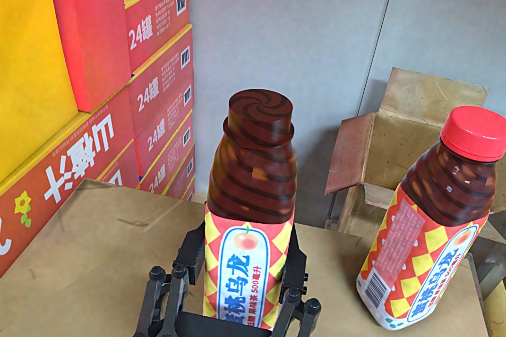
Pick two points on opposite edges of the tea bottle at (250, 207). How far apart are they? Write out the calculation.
Physical span ≈ 5.1 cm
Edges: (206, 202), (294, 213)
Span in pixels = √((294 - 206)² + (213 - 202)²) = 89 px
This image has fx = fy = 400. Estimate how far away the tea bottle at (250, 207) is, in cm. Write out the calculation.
Depth = focal length × physical span / span in pixels = 400 × 5.1 / 89 = 22.9 cm
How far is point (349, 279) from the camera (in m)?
0.399
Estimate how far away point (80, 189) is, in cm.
45.6
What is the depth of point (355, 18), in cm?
71.6
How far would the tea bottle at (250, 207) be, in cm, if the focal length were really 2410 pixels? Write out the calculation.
Depth = focal length × physical span / span in pixels = 2410 × 5.1 / 89 = 138.1 cm
